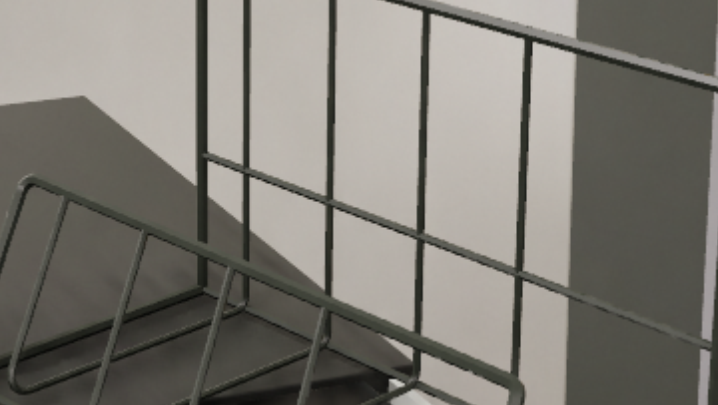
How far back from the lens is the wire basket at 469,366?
54.2 cm
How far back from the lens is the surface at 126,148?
85.8 cm
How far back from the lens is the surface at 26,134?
87.4 cm
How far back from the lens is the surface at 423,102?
62.0 cm
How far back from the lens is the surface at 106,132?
87.7 cm
